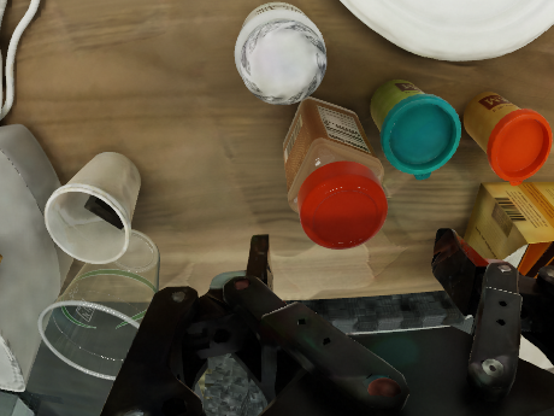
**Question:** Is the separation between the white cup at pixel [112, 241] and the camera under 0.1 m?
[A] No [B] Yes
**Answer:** A

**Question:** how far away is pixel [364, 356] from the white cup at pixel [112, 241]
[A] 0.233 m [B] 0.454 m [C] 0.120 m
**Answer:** A

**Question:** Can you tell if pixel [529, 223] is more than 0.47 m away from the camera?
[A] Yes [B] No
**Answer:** B

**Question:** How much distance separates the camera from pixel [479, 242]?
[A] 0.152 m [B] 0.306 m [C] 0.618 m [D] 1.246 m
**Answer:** B

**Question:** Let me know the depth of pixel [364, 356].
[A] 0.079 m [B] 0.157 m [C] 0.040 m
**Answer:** A

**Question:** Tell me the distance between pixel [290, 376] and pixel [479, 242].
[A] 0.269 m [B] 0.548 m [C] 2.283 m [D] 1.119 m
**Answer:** A

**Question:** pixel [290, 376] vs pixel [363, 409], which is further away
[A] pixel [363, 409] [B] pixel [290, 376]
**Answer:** B

